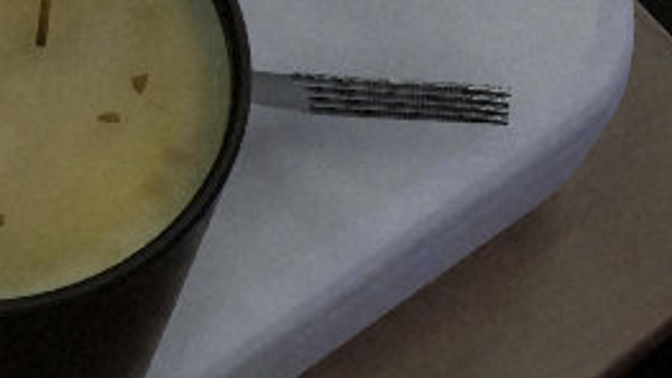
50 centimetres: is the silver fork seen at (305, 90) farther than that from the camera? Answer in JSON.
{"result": false}
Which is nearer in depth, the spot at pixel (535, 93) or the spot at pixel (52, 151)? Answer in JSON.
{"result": "spot at pixel (52, 151)"}
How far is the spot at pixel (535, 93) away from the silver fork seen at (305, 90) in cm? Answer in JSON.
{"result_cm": 6.3}
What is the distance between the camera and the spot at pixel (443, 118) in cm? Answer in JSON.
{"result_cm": 37.5}
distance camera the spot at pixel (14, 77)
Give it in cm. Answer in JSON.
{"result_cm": 26.6}
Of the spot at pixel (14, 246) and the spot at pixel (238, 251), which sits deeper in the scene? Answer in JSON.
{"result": "spot at pixel (238, 251)"}
